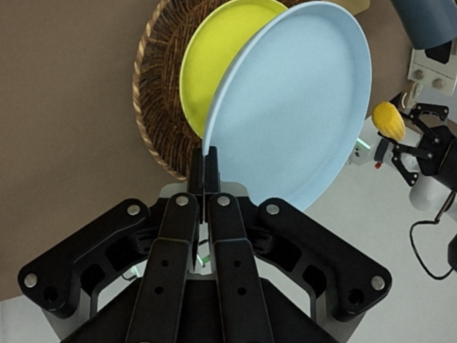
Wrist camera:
> In the end effector's frame, what displacement reaches the blue mug at x=445, y=21?
25.2 cm right, 11.6 cm up, 7.1 cm forward.
> How does the arm need to move the fingertips, in the gripper frame, to reach the brown wicker basket at x=171, y=50?
3.5 cm left, 4.1 cm up, 12.7 cm forward.
